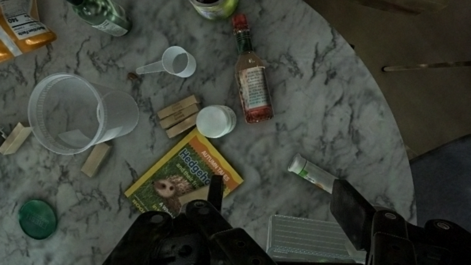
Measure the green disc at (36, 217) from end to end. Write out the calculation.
Real size ≈ 8.6 cm
Edge pixels: (23, 204), (52, 233)
Apparent size = √((52 - 23)² + (233 - 204)²) = 41 px
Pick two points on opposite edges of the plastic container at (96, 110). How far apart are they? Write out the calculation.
Real size ≈ 10.8 cm
Edge pixels: (67, 154), (93, 83)
Apparent size = √((93 - 67)² + (154 - 83)²) = 76 px
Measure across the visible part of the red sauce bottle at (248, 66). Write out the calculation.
Real size ≈ 16.2 cm
Edge pixels: (240, 24), (260, 121)
Apparent size = √((260 - 240)² + (121 - 24)²) = 99 px
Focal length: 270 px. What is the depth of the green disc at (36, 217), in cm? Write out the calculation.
Depth = focal length × real size / apparent size = 270 × 8.6 / 41 = 56.6 cm
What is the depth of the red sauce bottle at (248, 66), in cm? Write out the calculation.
Depth = focal length × real size / apparent size = 270 × 16.2 / 99 = 44.2 cm
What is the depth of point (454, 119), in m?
1.124
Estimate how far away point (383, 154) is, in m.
0.463
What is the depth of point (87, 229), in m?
0.548
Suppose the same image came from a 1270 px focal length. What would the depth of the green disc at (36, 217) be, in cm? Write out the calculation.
Depth = focal length × real size / apparent size = 1270 × 8.6 / 41 = 266.4 cm
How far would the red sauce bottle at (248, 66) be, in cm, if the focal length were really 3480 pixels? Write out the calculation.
Depth = focal length × real size / apparent size = 3480 × 16.2 / 99 = 569.5 cm
